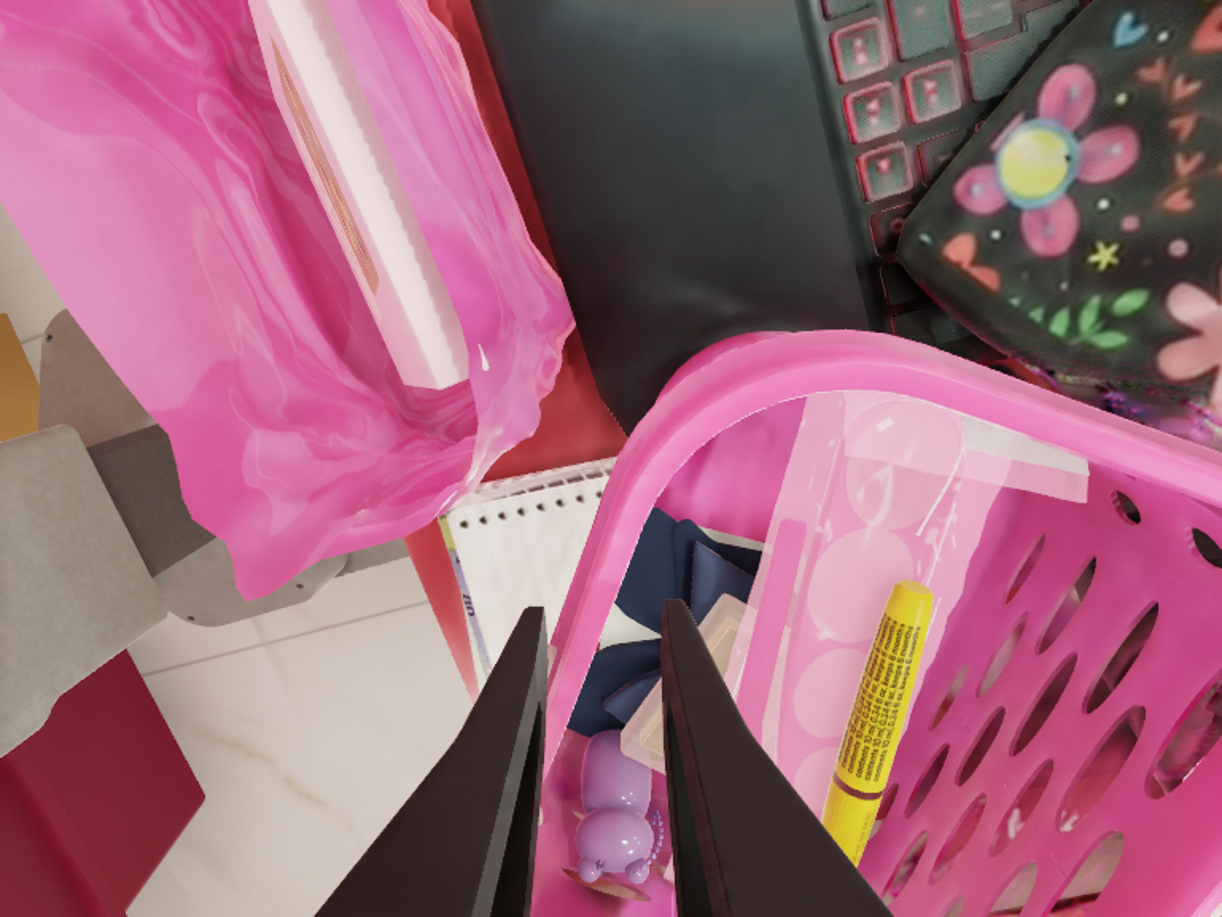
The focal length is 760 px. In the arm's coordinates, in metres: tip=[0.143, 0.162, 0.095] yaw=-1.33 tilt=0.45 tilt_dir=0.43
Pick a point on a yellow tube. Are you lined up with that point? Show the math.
Yellow tube: at (883, 661)
Where the gripper would land: (613, 579)
Gap right in the picture: about 0.078 m
Gap up in the picture: about -0.064 m
Picture right, in the arm's axes = (cos(yaw), sin(yaw)) = (cos(-1.33), sin(-1.33)) = (0.238, -0.971)
Picture up, in the arm's axes = (-sin(yaw), cos(yaw)) = (0.971, 0.238)
Move = gap right * picture right + gap up * picture up = 0.078 * (0.238, -0.971) + (-0.064) * (0.971, 0.238) = (-0.044, -0.091) m
New position = tip + move = (0.143, 0.162) + (-0.044, -0.091) = (0.099, 0.071) m
Length of the move = sqrt((-0.044)^2 + (-0.091)^2) = 0.101 m
Lined up (within 0.02 m)? 0.101 >= 0.02, so no
